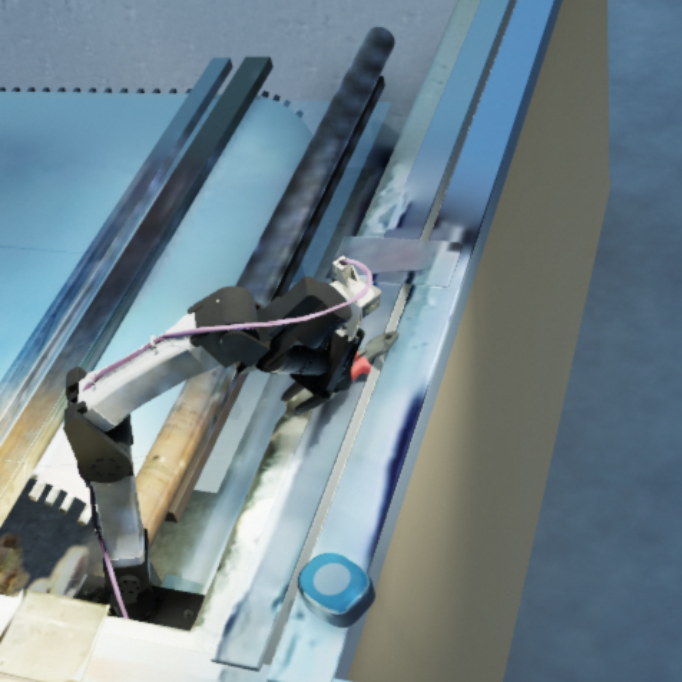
Distance of point (45, 364) from the lens?
(1) 7 ft
(2) 15 ft
Answer: 1
Compute the depth of the small rounded container @ (343, 579) in camera coordinates.
(1) 8 ft
(2) 3 ft
(3) 6 ft
(4) 4 ft
Answer: 4
Quick one: how much further out is the brown pipe @ (313, 174) than the flat grey strip @ (409, 257)?
(1) 2 ft
(2) 5 ft
Answer: 1
Can you see whether the brown rectangular beam @ (40, 427) or the red handled pliers @ (376, 350) is farther from the camera?
(1) the brown rectangular beam
(2) the red handled pliers
Answer: 1
